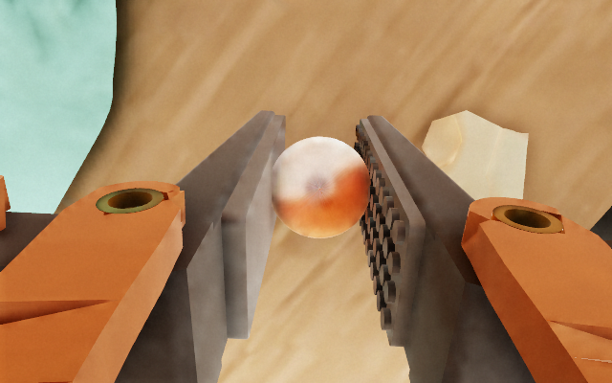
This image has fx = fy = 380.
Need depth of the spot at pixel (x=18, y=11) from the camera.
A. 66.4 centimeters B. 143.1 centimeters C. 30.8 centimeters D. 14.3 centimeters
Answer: D. 14.3 centimeters
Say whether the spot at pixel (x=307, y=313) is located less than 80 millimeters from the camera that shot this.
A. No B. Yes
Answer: A. No
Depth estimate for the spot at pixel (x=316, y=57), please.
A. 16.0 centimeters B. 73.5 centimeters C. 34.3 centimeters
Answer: A. 16.0 centimeters
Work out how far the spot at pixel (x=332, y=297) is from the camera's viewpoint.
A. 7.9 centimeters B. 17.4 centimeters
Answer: B. 17.4 centimeters
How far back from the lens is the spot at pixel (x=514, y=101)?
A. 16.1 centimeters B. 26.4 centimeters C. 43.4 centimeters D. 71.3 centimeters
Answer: A. 16.1 centimeters
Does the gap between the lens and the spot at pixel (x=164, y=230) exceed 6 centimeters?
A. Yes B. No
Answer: B. No
